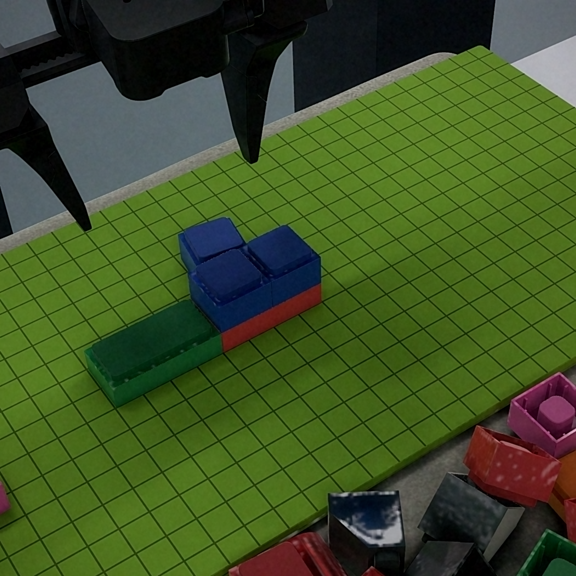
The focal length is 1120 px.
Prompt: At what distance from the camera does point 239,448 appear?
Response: 21.5 inches

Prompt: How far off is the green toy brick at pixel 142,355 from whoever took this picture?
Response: 22.2 inches

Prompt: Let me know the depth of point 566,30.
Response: 89.1 inches

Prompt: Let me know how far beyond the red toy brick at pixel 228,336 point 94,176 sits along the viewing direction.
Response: 54.9 inches

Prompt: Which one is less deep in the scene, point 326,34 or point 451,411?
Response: point 451,411

